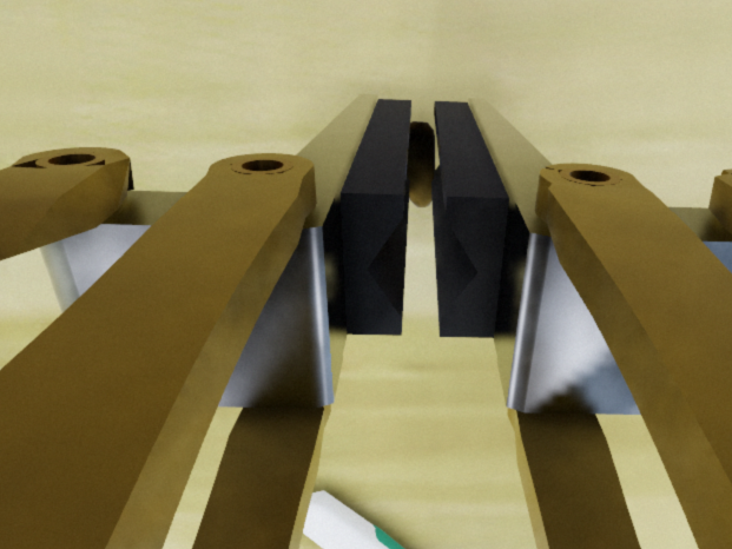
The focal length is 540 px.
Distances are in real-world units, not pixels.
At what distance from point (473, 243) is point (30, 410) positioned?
0.171 feet

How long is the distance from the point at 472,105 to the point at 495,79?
0.043 metres

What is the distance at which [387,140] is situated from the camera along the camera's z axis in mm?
90

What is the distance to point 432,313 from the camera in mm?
180

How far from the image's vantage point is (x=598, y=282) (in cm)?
3.5

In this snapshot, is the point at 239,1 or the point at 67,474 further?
the point at 239,1

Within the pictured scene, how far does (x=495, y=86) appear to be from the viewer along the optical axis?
0.152 m

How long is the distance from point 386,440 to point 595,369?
0.507 feet

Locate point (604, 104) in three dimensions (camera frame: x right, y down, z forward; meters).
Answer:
(0.069, -0.049, 0.151)

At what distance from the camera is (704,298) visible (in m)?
0.030

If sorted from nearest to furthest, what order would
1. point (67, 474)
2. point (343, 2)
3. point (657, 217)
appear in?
point (67, 474)
point (657, 217)
point (343, 2)

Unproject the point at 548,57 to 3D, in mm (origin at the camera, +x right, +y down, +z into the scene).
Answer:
(51, -60, 148)

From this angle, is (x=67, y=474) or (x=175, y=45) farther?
(x=175, y=45)

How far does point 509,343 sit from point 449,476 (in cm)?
16.3

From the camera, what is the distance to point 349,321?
0.074m

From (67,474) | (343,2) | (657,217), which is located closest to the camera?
(67,474)

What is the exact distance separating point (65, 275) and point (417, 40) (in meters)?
0.120

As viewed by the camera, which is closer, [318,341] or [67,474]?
[67,474]

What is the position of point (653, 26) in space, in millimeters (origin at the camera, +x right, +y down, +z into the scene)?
(79, -67, 143)

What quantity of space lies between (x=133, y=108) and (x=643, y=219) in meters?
0.153

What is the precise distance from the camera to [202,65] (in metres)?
0.156

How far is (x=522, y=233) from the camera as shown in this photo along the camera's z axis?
0.181ft

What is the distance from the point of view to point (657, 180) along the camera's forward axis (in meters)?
0.158
